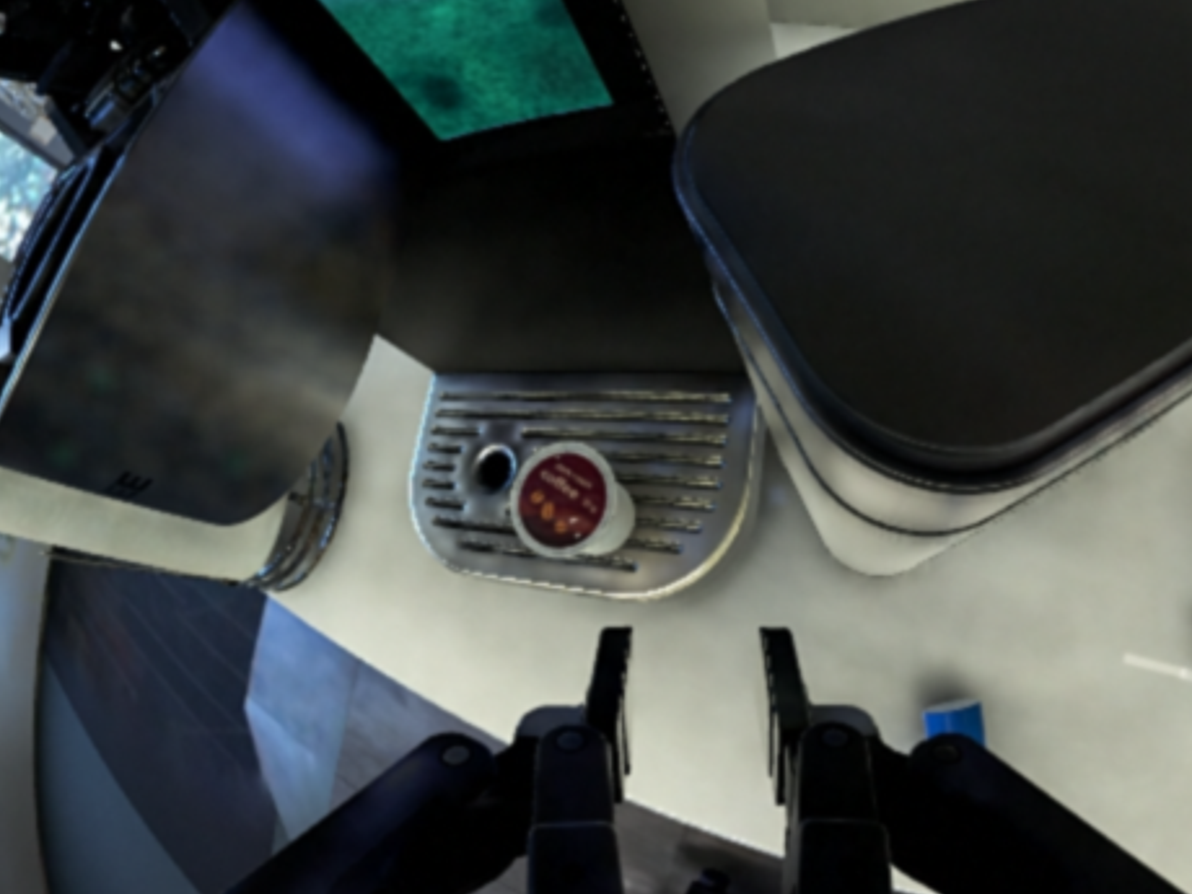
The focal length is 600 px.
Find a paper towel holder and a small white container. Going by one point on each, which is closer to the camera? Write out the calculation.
Paper towel holder: at (338, 511), depth ≈ 39.3 cm
Small white container: at (571, 493), depth ≈ 25.2 cm
Depths: 25.2 < 39.3
Answer: small white container
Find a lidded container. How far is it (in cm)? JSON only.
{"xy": [970, 250], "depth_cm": 10.2}
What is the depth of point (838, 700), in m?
0.289
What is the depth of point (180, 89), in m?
0.075
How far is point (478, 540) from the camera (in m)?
0.313
